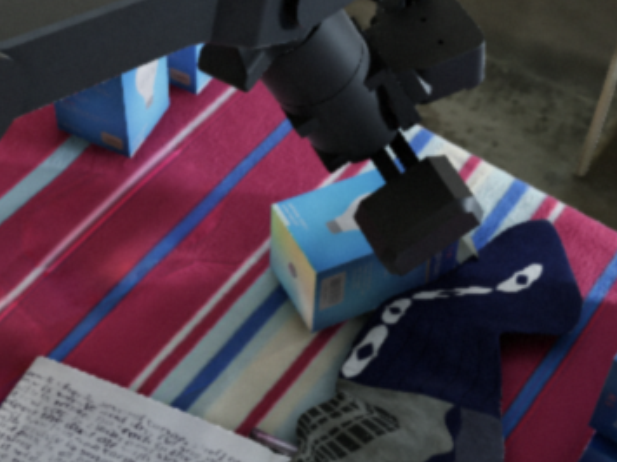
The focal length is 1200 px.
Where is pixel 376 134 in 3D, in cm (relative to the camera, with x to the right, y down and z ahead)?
(3.8, -5.3, 66.5)

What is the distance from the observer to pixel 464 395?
2.533ft

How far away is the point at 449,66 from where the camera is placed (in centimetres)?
65.5

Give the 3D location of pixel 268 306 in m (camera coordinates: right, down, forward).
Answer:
(-0.028, 0.052, 0.824)

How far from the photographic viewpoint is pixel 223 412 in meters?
0.766

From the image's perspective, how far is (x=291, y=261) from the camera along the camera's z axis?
2.633 ft

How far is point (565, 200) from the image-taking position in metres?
1.976

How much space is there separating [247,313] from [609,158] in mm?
1356

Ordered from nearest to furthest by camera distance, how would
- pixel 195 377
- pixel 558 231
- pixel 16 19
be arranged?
pixel 16 19 → pixel 195 377 → pixel 558 231

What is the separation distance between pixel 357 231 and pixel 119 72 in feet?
1.091

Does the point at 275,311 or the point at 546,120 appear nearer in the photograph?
the point at 275,311

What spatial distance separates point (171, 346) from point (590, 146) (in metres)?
1.313

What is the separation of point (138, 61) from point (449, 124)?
1634 mm

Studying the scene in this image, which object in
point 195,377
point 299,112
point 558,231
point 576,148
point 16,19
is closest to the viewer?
point 16,19

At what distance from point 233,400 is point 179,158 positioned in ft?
0.728

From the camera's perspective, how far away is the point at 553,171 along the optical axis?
2.019 m

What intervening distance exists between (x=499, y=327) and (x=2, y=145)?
0.400 meters

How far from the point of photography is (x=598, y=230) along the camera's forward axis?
88.5cm

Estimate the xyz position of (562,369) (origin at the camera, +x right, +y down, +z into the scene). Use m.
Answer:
(0.170, 0.092, 0.801)

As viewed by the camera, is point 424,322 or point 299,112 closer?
point 299,112

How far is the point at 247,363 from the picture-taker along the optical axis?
792 millimetres

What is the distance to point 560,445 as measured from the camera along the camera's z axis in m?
0.762

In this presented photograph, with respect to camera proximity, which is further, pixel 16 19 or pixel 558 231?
pixel 558 231
